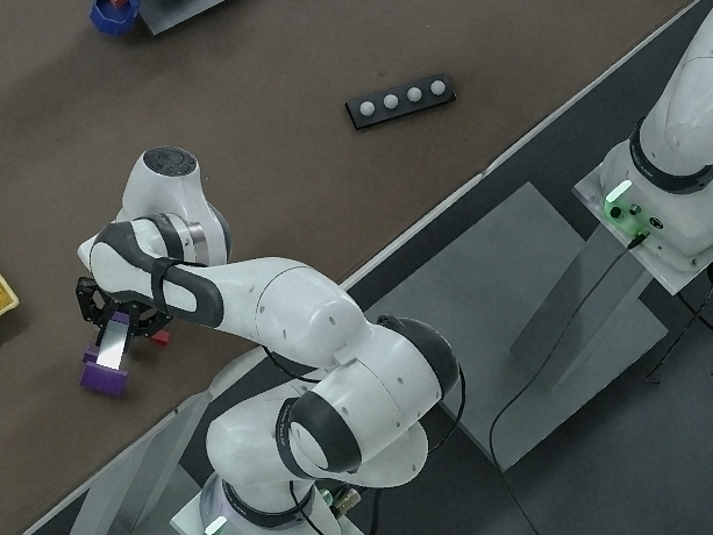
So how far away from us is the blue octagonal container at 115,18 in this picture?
4.42 metres
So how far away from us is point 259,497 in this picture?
4.16 metres
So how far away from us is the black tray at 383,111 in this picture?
4.50 metres
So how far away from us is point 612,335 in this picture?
5.28 metres
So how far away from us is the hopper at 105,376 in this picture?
4.18 metres
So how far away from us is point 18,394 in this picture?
4.21 metres
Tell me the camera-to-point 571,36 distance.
4.64 metres
